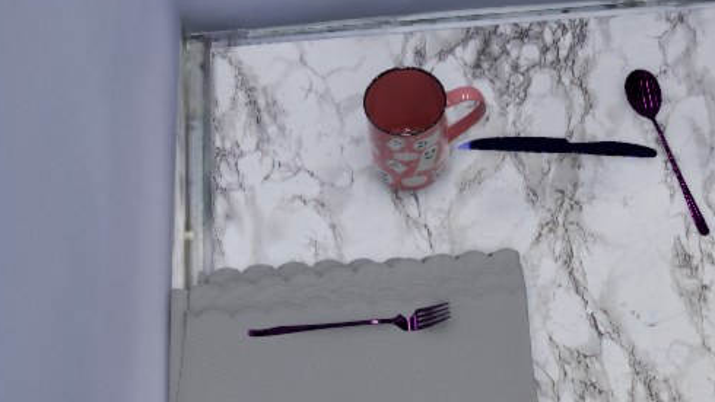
The pinkish-red cup near (397,144) appears at a camera distance of 1.75 m.
Along the camera's viewing axis, the surface at (317,3) is 1.98 m out.
The picture puts the knife near (545,146) at a depth of 1.85 m.
The picture puts the purple fork near (407,325) at a depth of 1.75 m.
The distance separating the surface at (240,361) and the purple fork near (407,325) is roughly 0.18 m.
